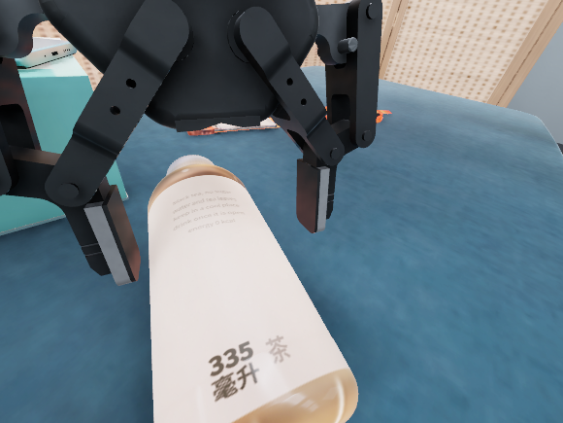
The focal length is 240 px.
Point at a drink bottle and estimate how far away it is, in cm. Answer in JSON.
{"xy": [263, 402], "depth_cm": 6.2}
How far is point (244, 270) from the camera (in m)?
0.092
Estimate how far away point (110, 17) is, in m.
0.066
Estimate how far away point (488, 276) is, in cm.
19.0
